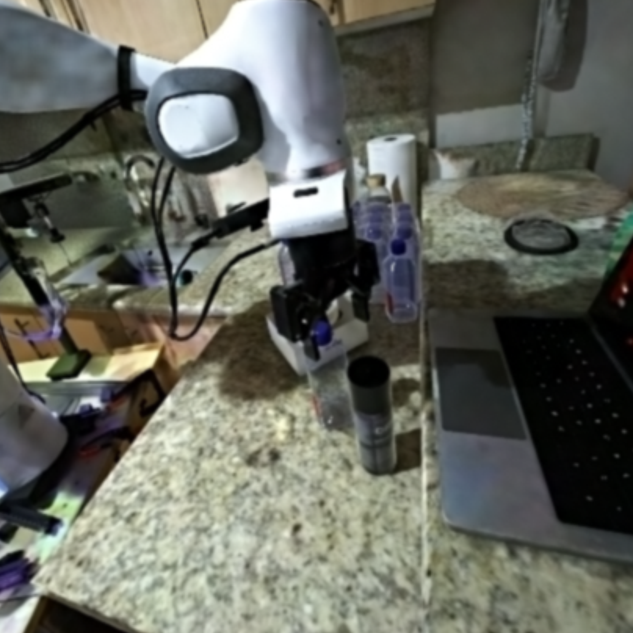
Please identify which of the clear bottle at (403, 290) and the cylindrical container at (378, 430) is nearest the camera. The cylindrical container
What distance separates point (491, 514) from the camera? 0.344 m
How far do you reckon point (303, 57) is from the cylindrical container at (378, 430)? 0.411 m
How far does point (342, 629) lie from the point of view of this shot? 0.415 m
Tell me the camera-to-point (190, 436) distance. 0.617 m
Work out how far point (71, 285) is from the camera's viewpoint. 1.151 m
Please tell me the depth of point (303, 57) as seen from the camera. 0.230 m
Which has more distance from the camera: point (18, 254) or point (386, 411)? Point (18, 254)
